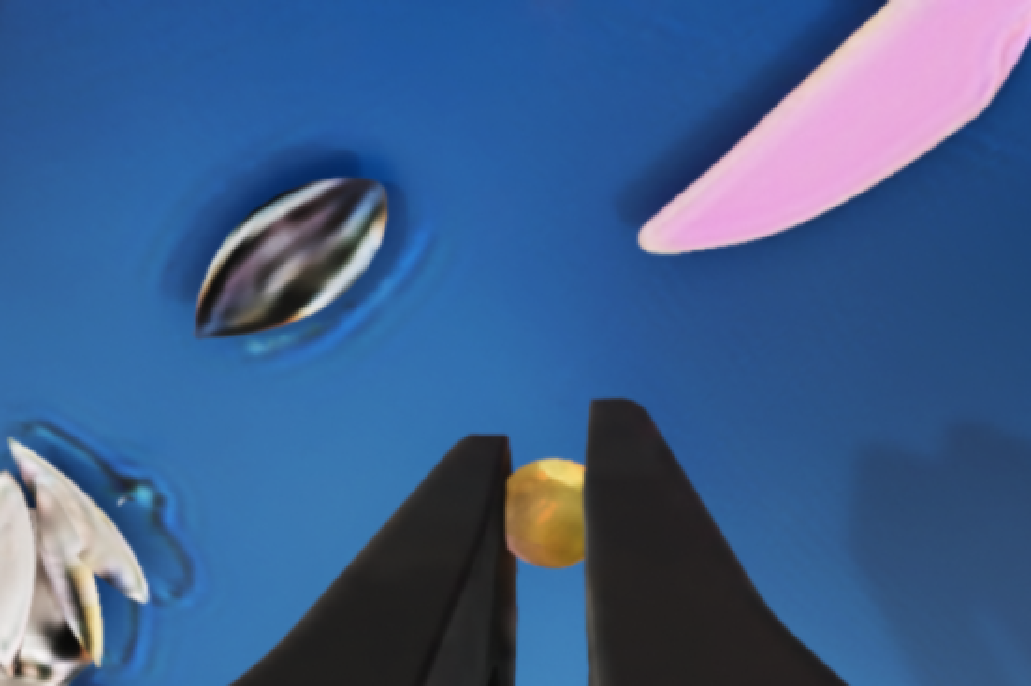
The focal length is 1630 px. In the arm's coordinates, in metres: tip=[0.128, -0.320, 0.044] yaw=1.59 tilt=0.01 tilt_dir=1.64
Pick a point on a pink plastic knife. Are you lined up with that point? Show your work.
Pink plastic knife: pixel (820, 131)
Going straight down, the gripper lands at: (568, 152)
Offset right in the image ≈ 0.022 m
Offset up in the image ≈ 0.003 m
Image right, in the arm's axes = (cos(yaw), sin(yaw)) = (cos(1.59), sin(1.59)) = (-0.019, 1.000)
Image up, in the arm's axes = (-sin(yaw), cos(yaw)) = (-1.000, -0.019)
Move = offset right × image right + offset up × image up = 0.022 × (-0.019, 1.000) + 0.003 × (-1.000, -0.019) = (-0.003, 0.022) m
Goal = tip + move = (0.128, -0.320) + (-0.003, 0.022) = (0.125, -0.298) m
Distance to move = √((-0.003)² + 0.022²) = 0.022 m
Lined up (within 0.02 m)? 0.022 ≥ 0.02, so no
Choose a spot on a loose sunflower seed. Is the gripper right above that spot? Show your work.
Loose sunflower seed: pixel (305, 221)
Going straight down, the gripper lands at: (568, 152)
Offset right in the image ≈ -0.022 m
Offset up in the image ≈ -0.005 m
Image right, in the arm's axes = (cos(yaw), sin(yaw)) = (cos(1.59), sin(1.59)) = (-0.019, 1.000)
Image up, in the arm's axes = (-sin(yaw), cos(yaw)) = (-1.000, -0.019)
Move = offset right × image right + offset up × image up = -0.022 × (-0.019, 1.000) + (-0.005) × (-1.000, -0.019) = (0.005, -0.022) m
Goal = tip + move = (0.128, -0.320) + (0.005, -0.022) = (0.133, -0.342) m
Distance to move = √(0.005² + (-0.022)²) = 0.023 m
Lined up (within 0.02 m)? 0.023 ≥ 0.02, so no
